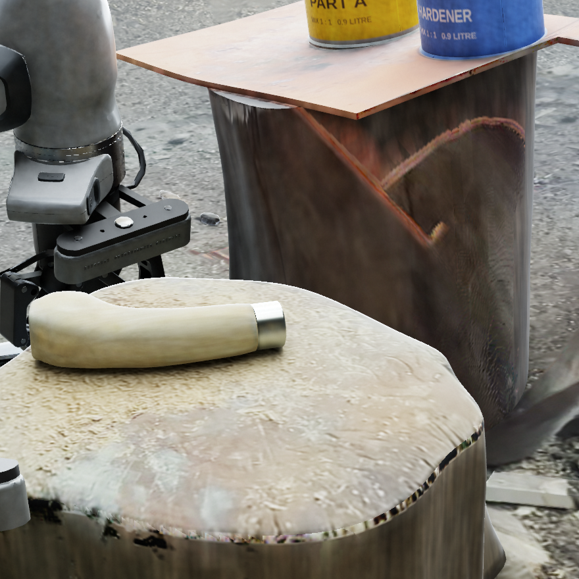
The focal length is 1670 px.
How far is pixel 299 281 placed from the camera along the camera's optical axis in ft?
4.28

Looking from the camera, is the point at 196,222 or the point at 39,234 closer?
the point at 39,234

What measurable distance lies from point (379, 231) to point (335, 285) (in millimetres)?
55

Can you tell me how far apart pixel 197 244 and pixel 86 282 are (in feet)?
1.08

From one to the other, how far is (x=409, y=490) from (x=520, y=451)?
1.217 ft

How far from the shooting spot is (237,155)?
4.358 feet

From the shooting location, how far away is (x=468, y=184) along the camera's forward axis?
4.204 ft

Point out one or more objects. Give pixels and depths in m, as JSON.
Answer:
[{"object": "thin board", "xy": [281, 49], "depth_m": 1.391}, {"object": "pale wooden knife handle", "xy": [59, 330], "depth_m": 1.061}]

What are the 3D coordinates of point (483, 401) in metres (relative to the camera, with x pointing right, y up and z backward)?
(0.156, -0.090, -1.340)

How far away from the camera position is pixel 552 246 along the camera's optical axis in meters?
1.69

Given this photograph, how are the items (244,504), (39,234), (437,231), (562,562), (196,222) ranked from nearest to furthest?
(244,504) → (562,562) → (437,231) → (39,234) → (196,222)

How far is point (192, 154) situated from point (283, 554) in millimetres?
1080

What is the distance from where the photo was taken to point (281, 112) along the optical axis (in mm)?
1247

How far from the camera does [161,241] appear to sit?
134.2cm

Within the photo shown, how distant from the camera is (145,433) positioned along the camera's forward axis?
1.01 meters

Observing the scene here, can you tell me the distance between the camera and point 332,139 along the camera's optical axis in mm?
1247

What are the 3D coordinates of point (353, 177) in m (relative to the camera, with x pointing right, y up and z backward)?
(0.048, 0.084, -1.255)

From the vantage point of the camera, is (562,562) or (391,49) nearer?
(562,562)
